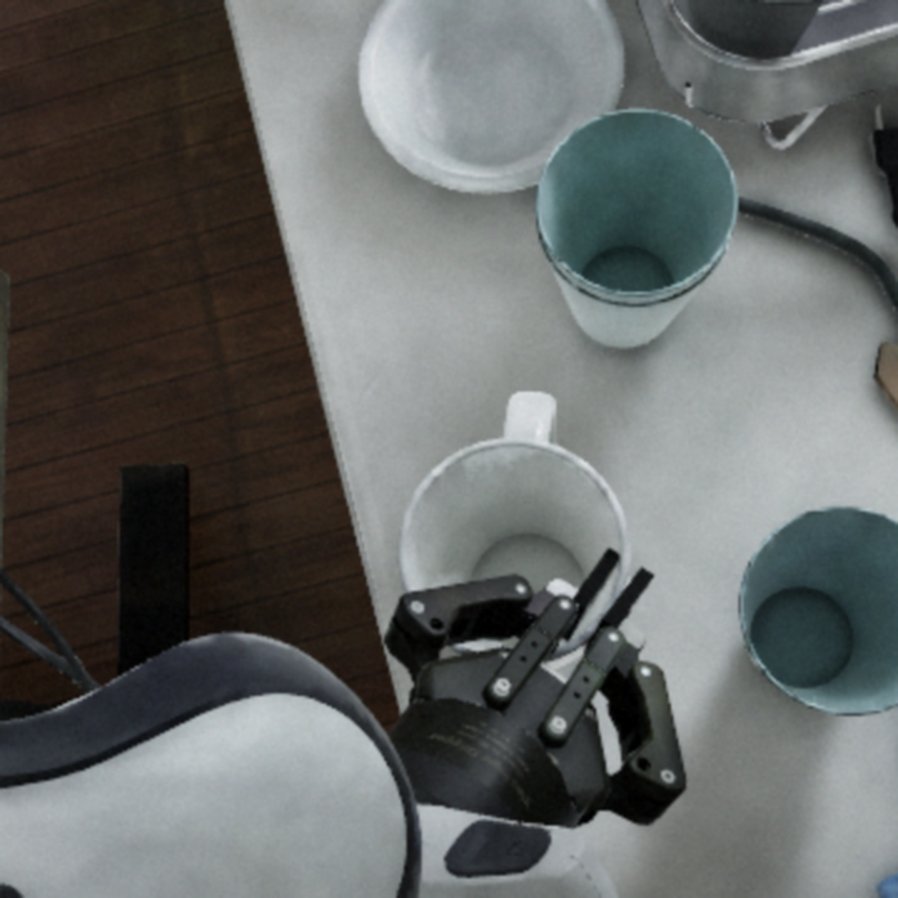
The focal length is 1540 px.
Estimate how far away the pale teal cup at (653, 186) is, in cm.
69.6
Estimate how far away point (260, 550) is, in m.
1.74
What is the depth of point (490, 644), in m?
0.76
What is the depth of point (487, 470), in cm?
68.2
